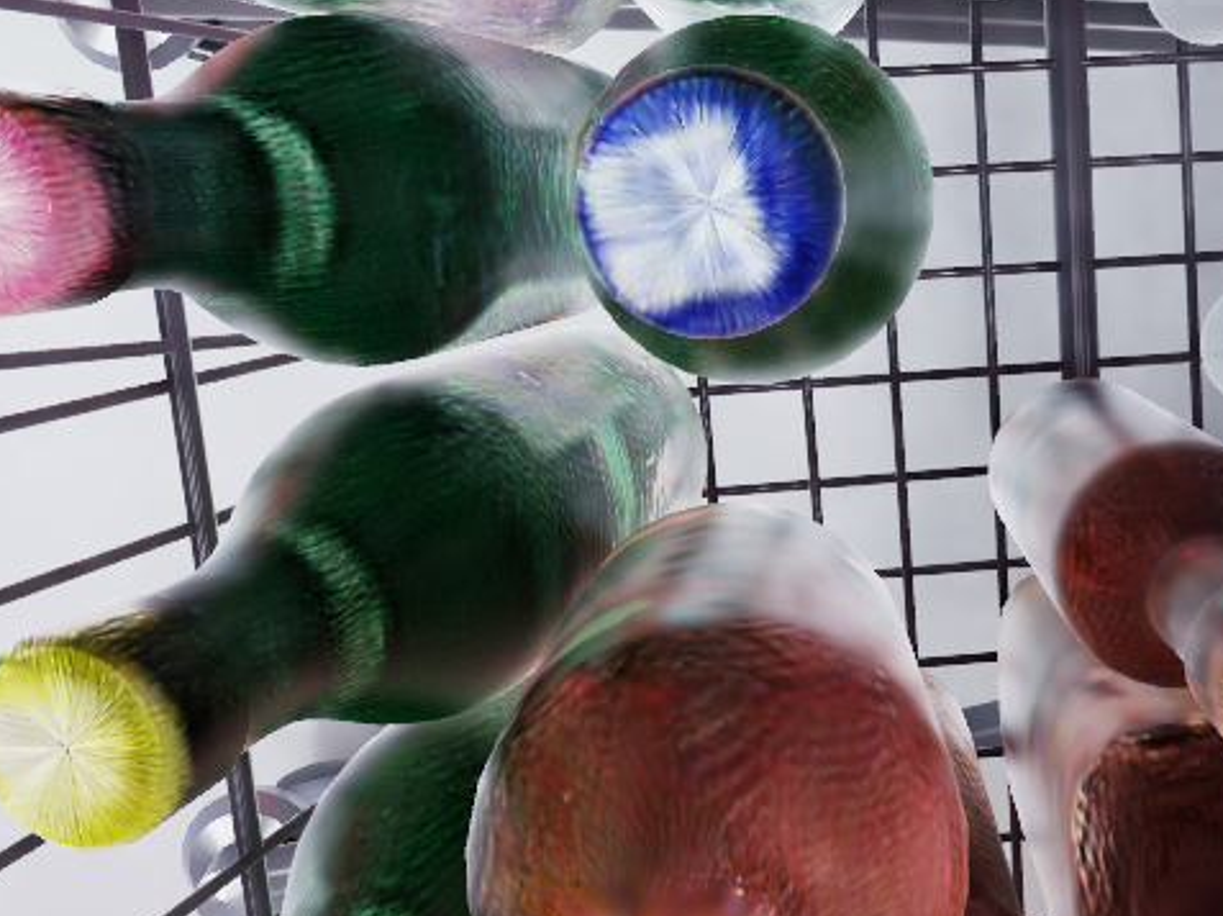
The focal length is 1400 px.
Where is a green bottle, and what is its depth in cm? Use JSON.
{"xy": [516, 478], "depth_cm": 24.7}
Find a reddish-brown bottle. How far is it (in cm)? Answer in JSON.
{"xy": [703, 886], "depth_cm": 16.2}
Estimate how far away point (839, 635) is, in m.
0.200
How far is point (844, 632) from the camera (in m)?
0.203
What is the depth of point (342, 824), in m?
0.248
